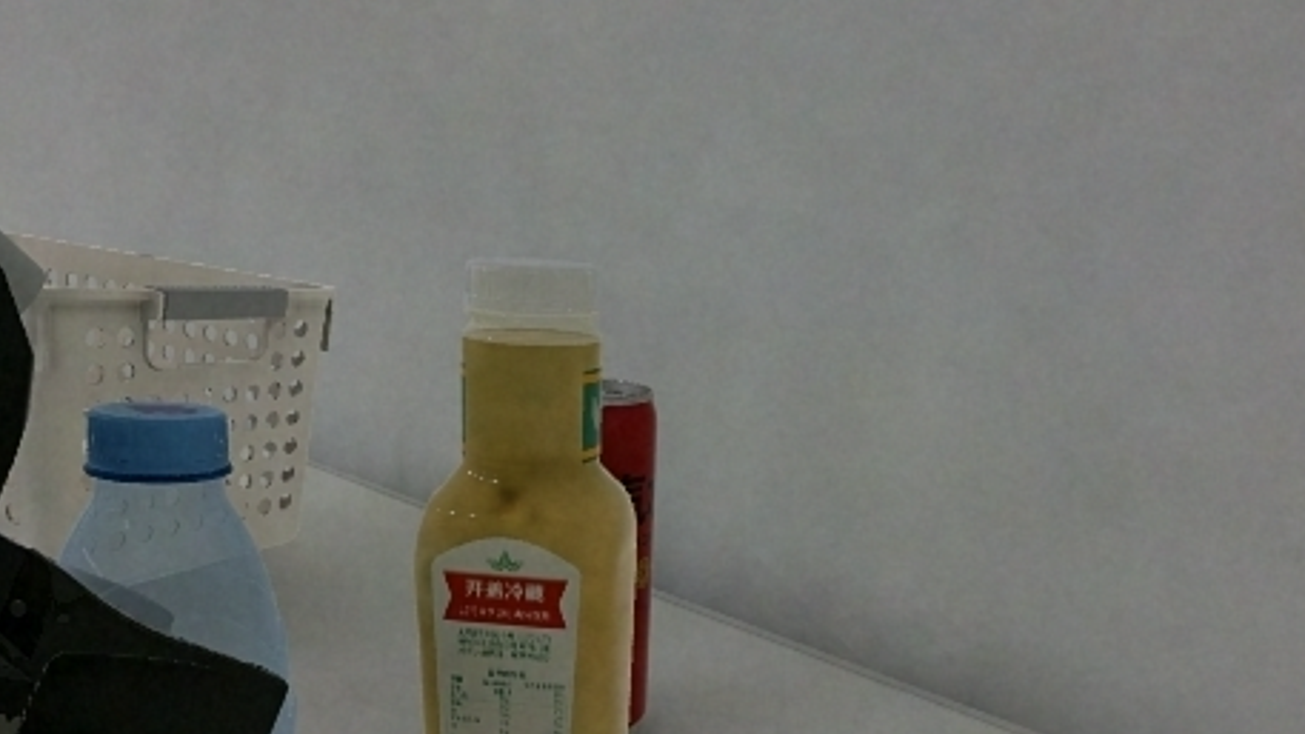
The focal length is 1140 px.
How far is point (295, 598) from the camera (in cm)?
62.5
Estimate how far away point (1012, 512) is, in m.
0.50
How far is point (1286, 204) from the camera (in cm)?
40.7
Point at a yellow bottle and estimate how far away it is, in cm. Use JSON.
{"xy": [538, 709], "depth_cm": 34.0}
